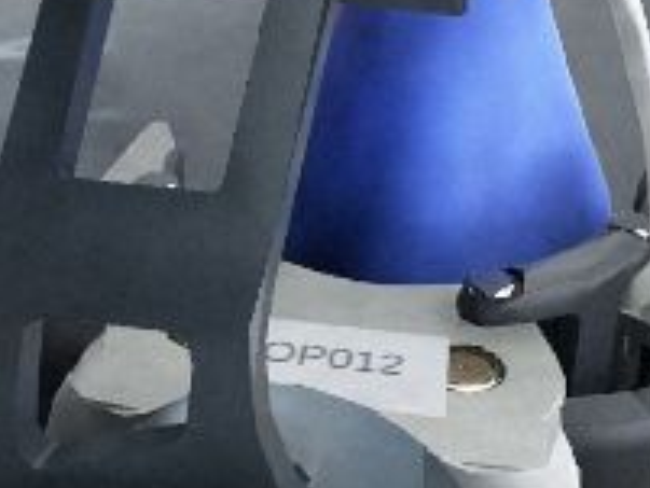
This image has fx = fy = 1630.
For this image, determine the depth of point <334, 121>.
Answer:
Approximately 0.296 meters.
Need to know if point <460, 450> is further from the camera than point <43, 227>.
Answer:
Yep.
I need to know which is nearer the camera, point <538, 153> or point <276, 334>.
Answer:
Point <276, 334>.
